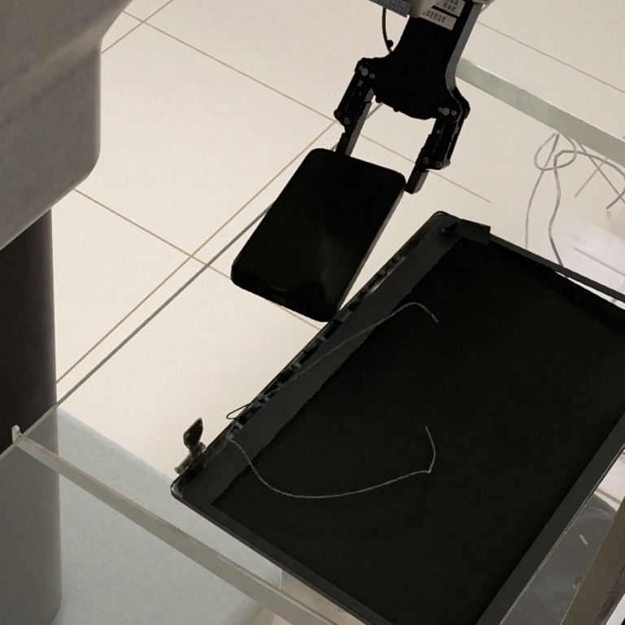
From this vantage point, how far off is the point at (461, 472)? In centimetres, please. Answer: 97.9
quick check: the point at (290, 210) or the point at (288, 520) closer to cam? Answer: point at (288, 520)
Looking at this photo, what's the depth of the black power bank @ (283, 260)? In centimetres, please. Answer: 107.3
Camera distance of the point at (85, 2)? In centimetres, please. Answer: 97.7
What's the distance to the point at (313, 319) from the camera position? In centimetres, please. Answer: 105.5
